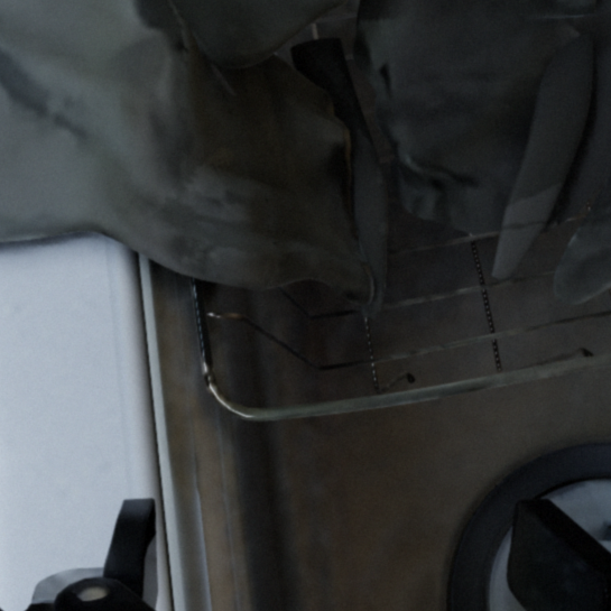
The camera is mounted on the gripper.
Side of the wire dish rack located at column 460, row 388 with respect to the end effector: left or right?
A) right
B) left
A
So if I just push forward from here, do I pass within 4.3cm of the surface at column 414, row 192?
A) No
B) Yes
A
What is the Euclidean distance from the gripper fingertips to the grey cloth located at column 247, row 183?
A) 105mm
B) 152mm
B
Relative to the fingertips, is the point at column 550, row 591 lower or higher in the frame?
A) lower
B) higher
A
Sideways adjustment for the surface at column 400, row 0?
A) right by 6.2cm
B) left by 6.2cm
A
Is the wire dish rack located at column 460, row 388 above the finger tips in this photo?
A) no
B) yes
B
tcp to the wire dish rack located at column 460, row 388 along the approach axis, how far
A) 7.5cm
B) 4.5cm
A
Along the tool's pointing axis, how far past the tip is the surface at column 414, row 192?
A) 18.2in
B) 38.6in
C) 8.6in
C
